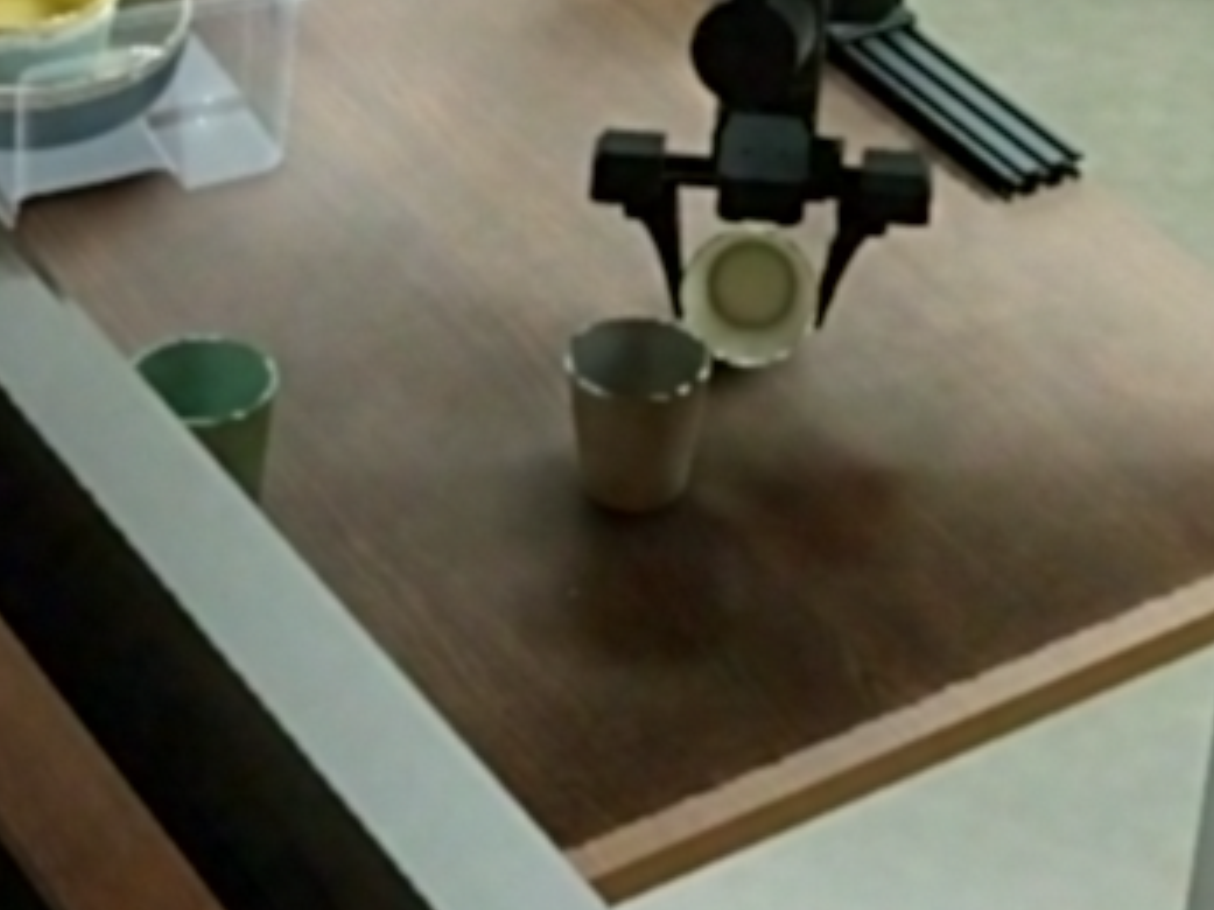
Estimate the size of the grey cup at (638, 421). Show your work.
Actual size: about 10.4 cm
Opposite edges: (638, 315), (638, 511)
Size in pixels = 511 - 315 = 196 px
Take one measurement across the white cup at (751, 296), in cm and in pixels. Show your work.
Actual size: about 7.8 cm
Opposite edges: (703, 248), (797, 342)
Size in pixels = sqrt((797 - 703)^2 + (342 - 248)^2) = 133 px
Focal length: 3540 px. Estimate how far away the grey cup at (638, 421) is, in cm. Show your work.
Distance = focal length * actual size / size in pixels = 3540 * 10.4 / 196 = 187.8 cm
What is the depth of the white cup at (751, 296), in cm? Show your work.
Distance = focal length * actual size / size in pixels = 3540 * 7.8 / 133 = 207.6 cm
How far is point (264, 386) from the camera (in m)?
1.842
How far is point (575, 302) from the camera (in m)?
2.051
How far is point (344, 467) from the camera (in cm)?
190.4
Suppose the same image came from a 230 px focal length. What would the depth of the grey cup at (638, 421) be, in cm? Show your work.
Distance = focal length * actual size / size in pixels = 230 * 10.4 / 196 = 12.2 cm
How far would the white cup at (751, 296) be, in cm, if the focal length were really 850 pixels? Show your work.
Distance = focal length * actual size / size in pixels = 850 * 7.8 / 133 = 49.8 cm
